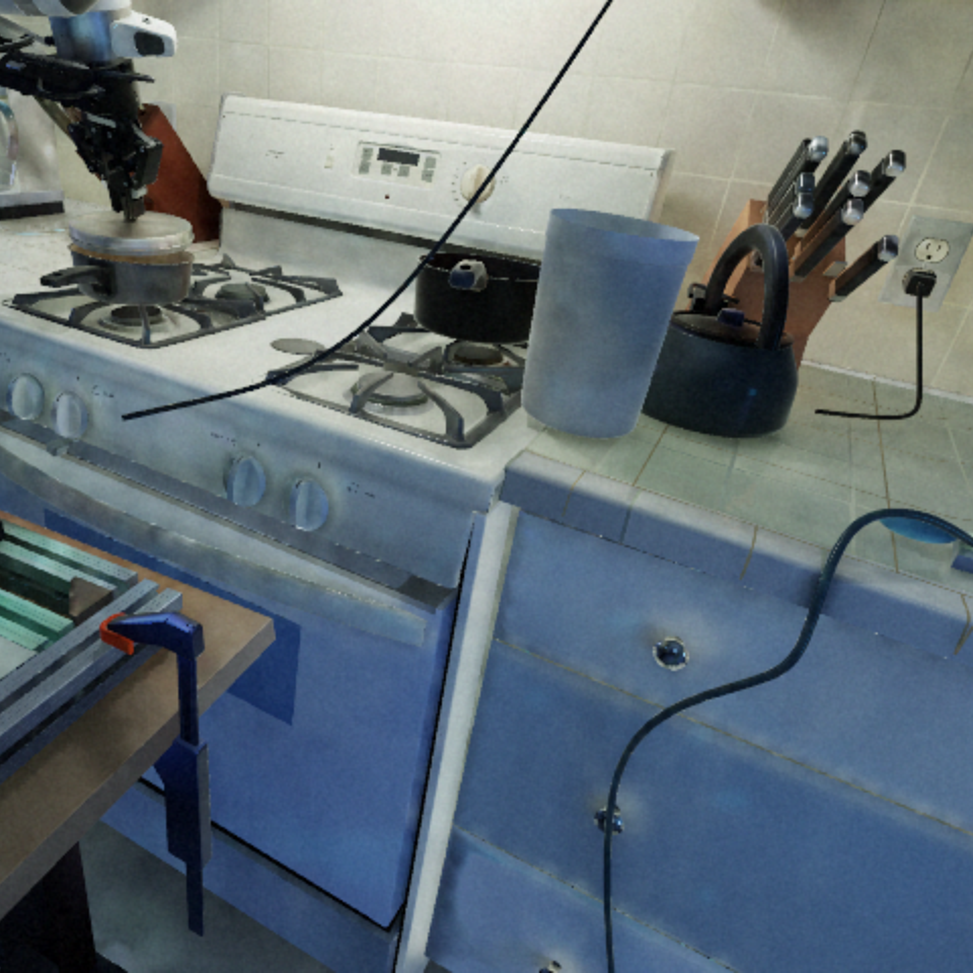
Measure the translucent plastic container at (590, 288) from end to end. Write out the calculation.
Real span ≈ 23.7 cm
Edge pixels: (582, 435), (625, 217)
Span in pixels = √((625 − 582)² + (435 − 217)²) = 222 px
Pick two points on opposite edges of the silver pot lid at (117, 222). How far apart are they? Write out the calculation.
Real span ≈ 15.0 cm
Edge pixels: (68, 222), (190, 222)
Span in pixels = 190 − 68 = 122 px
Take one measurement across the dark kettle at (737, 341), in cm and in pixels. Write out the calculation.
Real span ≈ 21.6 cm
Edge pixels: (708, 435), (774, 225)
Span in pixels = √((774 − 708)² + (435 − 225)²) = 220 px
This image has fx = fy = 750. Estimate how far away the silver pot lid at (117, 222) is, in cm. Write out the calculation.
Depth = focal length × real span ÷ span in pixels = 750 × 15.0 ÷ 122 = 92.2 cm
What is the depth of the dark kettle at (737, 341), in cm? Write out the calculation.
Depth = focal length × real span ÷ span in pixels = 750 × 21.6 ÷ 220 = 73.6 cm
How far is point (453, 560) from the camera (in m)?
0.69
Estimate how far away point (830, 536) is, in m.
0.64
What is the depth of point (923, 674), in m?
0.60
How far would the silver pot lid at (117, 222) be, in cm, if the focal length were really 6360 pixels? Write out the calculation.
Depth = focal length × real span ÷ span in pixels = 6360 × 15.0 ÷ 122 = 782.0 cm
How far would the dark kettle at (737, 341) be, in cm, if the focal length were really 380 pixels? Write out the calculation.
Depth = focal length × real span ÷ span in pixels = 380 × 21.6 ÷ 220 = 37.3 cm
